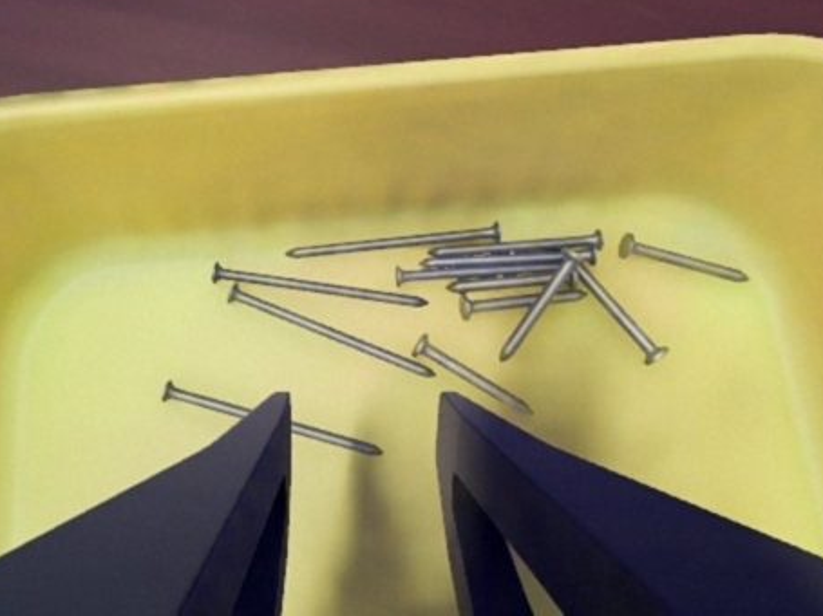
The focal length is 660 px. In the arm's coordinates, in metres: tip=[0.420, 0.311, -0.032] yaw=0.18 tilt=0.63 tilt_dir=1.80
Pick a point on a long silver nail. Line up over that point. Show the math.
Long silver nail: at (248, 279)
Spot straight below the gripper: (360, 425)
Gap right in the image ≈ -0.031 m
Gap up in the image ≈ 0.039 m
Image right, in the arm's axes = (cos(yaw), sin(yaw)) = (cos(0.18), sin(0.18)) = (0.984, 0.179)
Image up, in the arm's axes = (-sin(yaw), cos(yaw)) = (-0.179, 0.984)
Move = gap right × image right + gap up × image up = -0.031 × (0.984, 0.179) + 0.039 × (-0.179, 0.984) = (-0.037, 0.033) m
New position = tip + move = (0.420, 0.311) + (-0.037, 0.033) = (0.383, 0.344) m
Length of the move = √((-0.037)² + 0.033²) = 0.050 m
Lined up already (within 0.02 m)? 0.050 ≥ 0.02, so no
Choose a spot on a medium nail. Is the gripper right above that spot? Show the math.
Medium nail: at (550, 266)
Spot straight below the gripper: (360, 425)
Gap right in the image ≈ 0.053 m
Gap up in the image ≈ 0.043 m
Image right, in the arm's axes = (cos(yaw), sin(yaw)) = (cos(0.18), sin(0.18)) = (0.984, 0.179)
Image up, in the arm's axes = (-sin(yaw), cos(yaw)) = (-0.179, 0.984)
Move = gap right × image right + gap up × image up = 0.053 × (0.984, 0.179) + 0.043 × (-0.179, 0.984) = (0.044, 0.052) m
New position = tip + move = (0.420, 0.311) + (0.044, 0.052) = (0.464, 0.363) m
Length of the move = √(0.044² + 0.052²) = 0.068 m
Lined up (within 0.02 m)? 0.068 ≥ 0.02, so no
